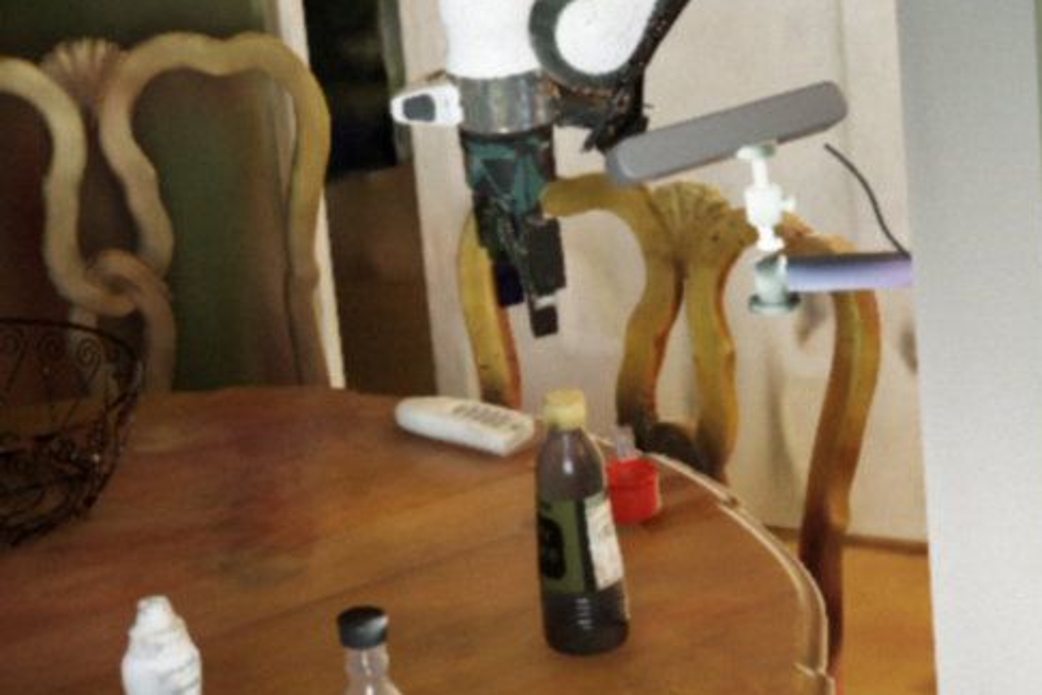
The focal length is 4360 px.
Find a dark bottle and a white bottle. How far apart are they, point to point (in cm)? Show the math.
Dark bottle: at (579, 488), depth ~ 337.5 cm
White bottle: at (174, 678), depth ~ 309.6 cm
Gap in the image plane ~ 30.5 cm
Depth gap = 337.5 - 309.6 = 27.9 cm
Straight-line distance = sqrt(gap in the image plane**2 + depth gap**2) = sqrt(30.5**2 + 27.9**2) = 41.3 cm
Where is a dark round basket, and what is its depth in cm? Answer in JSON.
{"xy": [11, 535], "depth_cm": 368.0}
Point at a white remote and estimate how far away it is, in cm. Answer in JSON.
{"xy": [494, 434], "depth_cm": 379.6}
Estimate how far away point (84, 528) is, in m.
3.723
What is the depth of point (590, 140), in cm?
324.4
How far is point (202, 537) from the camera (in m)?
3.689
